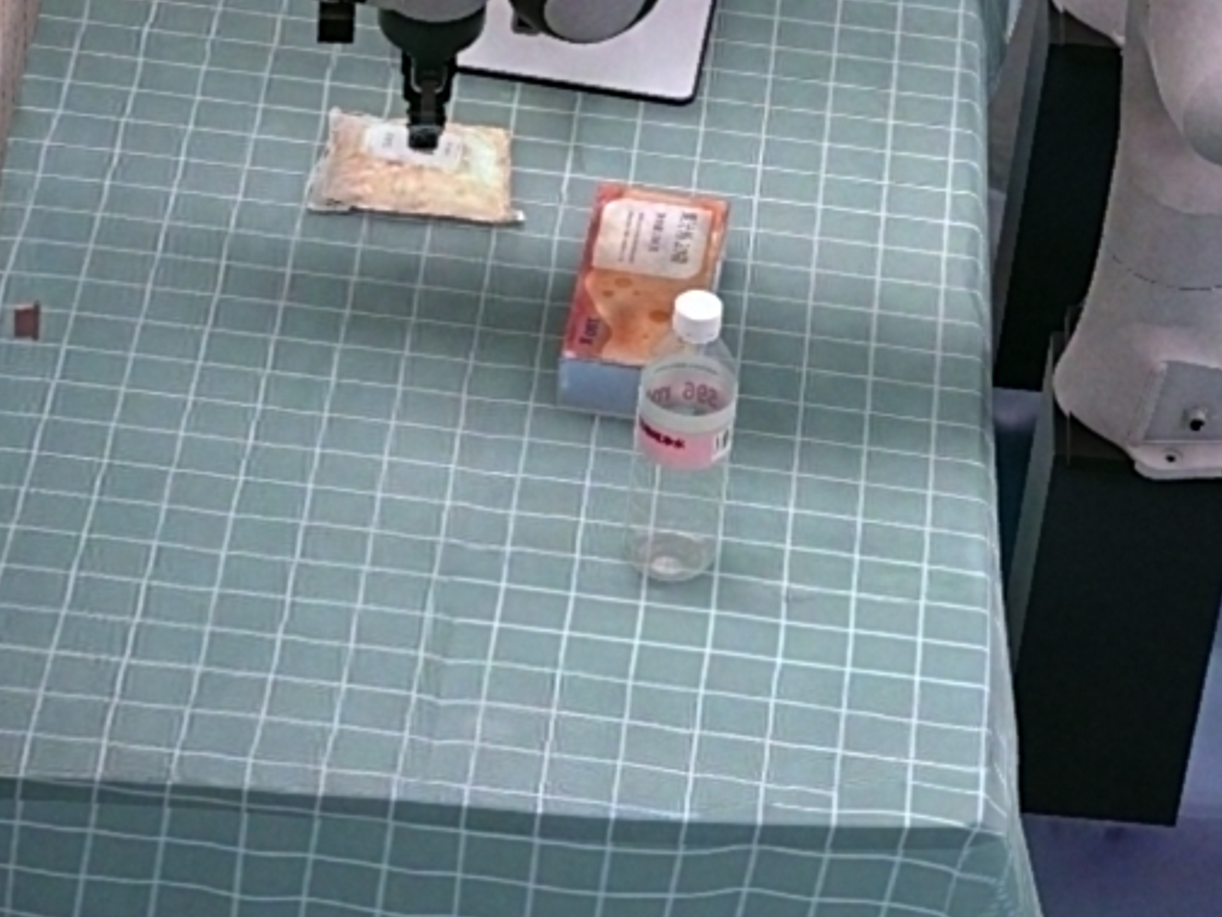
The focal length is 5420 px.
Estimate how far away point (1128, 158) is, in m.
3.750
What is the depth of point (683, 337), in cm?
356.3
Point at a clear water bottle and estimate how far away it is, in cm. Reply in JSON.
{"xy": [686, 511], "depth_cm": 363.1}
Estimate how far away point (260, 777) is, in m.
3.474
